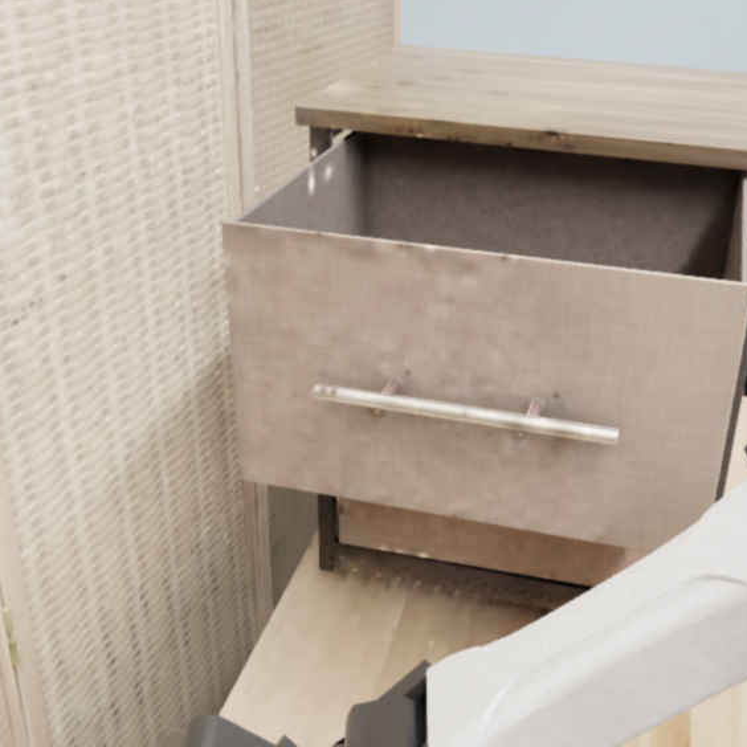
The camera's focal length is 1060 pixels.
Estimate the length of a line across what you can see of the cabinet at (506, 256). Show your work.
Physical size: about 52.8 cm
Endpoints: (479, 594), (523, 54)
Apparent size = sqrt((523 - 479)^2 + (594 - 54)^2) = 542 px
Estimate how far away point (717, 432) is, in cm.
65.7
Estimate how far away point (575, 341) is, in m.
0.654
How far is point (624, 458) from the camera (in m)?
0.683
